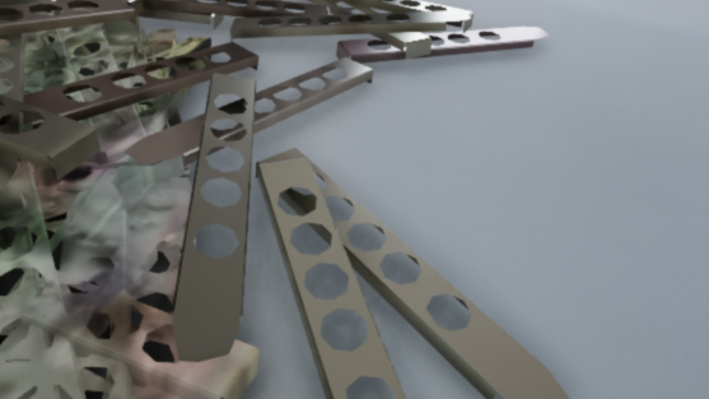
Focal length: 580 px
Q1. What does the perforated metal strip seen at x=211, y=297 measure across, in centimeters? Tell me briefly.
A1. Close to 1.7 cm.

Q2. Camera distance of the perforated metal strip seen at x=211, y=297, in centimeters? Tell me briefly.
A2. Around 14.4 cm.

